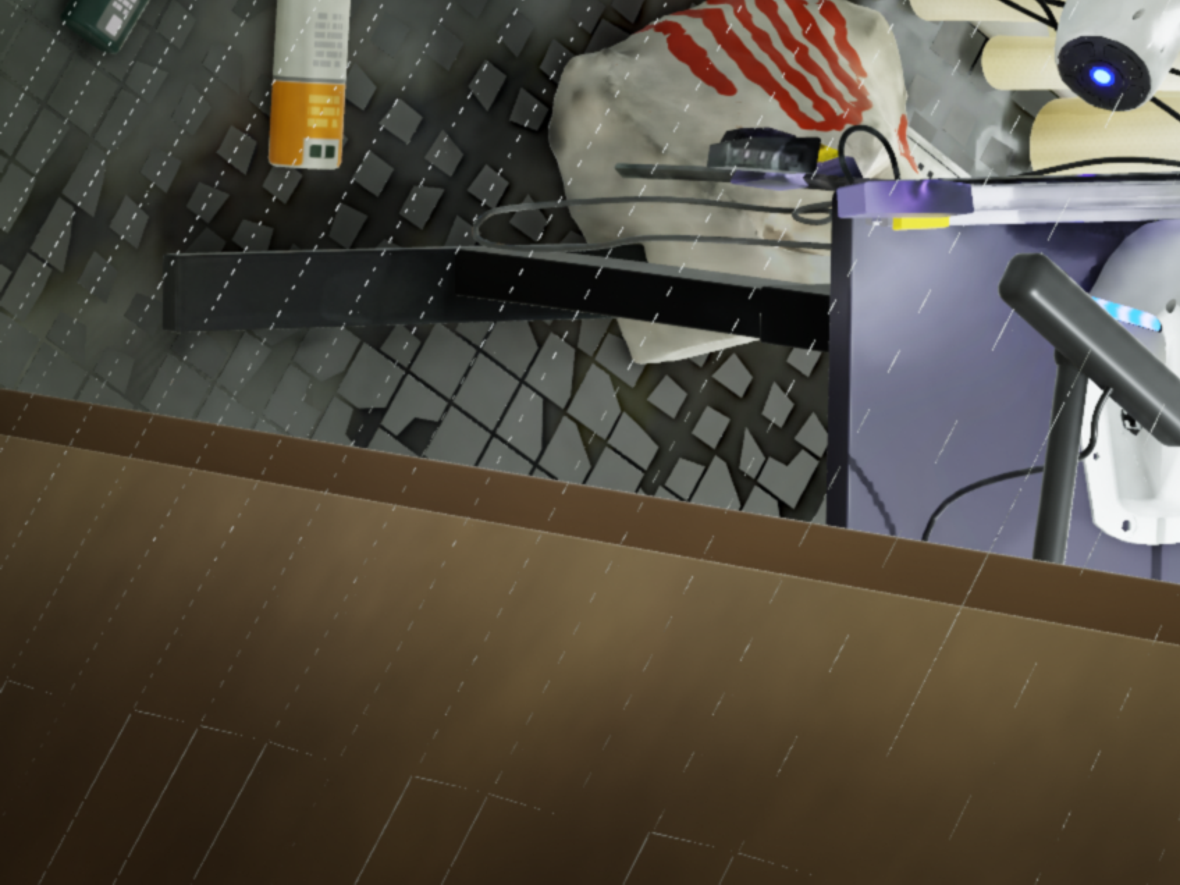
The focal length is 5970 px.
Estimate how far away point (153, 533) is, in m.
3.743
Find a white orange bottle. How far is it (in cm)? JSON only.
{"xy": [312, 56], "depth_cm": 474.8}
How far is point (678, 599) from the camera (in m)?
3.316
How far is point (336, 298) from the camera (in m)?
4.744
